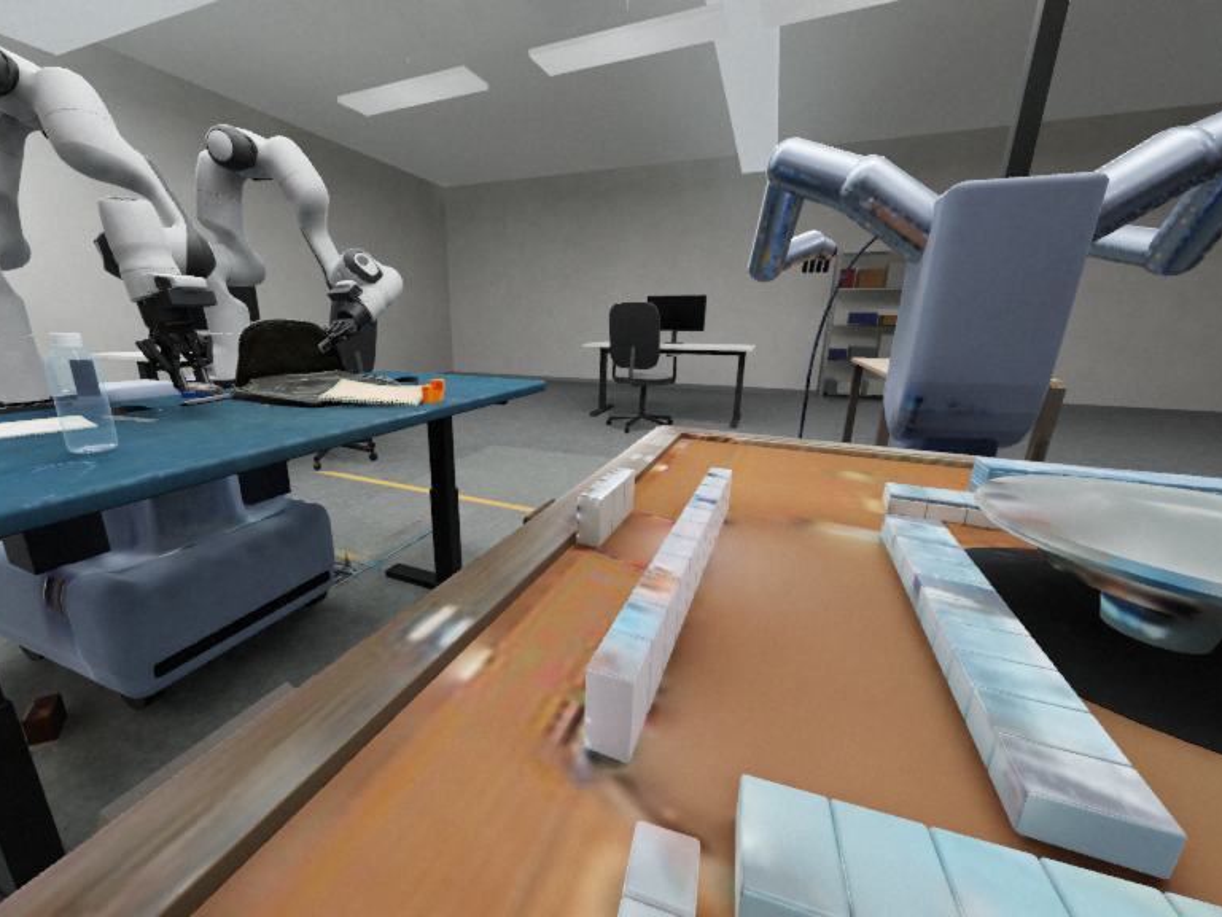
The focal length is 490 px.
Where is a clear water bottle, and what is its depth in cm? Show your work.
Location: (89, 414)
Edge pixels: (67, 347), (93, 451)
Span in the image = √((93 - 67)² + (451 - 347)²) = 107 px
Physical span ≈ 14.4 cm
Depth = focal length · physical span / span in the image = 490 · 14.4 / 107 = 65.9 cm
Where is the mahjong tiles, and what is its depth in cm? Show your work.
Location: (971, 631)
Edge pixels: (897, 572), (1127, 867)
Span in the image = √((1127 - 897)² + (867 - 572)²) = 374 px
Physical span ≈ 21.3 cm
Depth = focal length · physical span / span in the image = 490 · 21.3 / 374 = 27.9 cm
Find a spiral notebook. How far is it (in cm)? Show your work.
Location: (342, 394)
Edge pixels: (331, 389), (421, 396)
Span in the image = √((421 - 331)² + (396 - 389)²) = 90 px
Physical span ≈ 20.2 cm
Depth = focal length · physical span / span in the image = 490 · 20.2 / 90 = 110.0 cm
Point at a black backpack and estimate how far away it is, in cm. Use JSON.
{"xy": [287, 371], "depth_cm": 125.9}
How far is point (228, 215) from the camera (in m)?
1.38
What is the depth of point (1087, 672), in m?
0.29
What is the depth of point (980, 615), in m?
0.31
